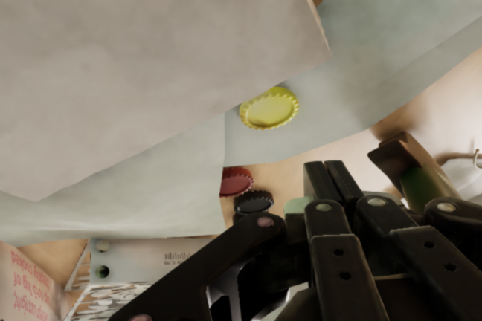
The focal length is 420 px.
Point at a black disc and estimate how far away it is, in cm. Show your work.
Position in the image: (265, 200)
Endpoints: (233, 205), (273, 198)
Size in the image = sqrt((273 - 233)**2 + (205 - 198)**2) = 41 px
Actual size ~ 3.1 cm
Distance from the camera = focal length * actual size / size in the image = 420 * 3.1 / 41 = 31.8 cm
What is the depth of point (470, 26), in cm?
19.5
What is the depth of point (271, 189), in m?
0.321
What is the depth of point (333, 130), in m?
0.248
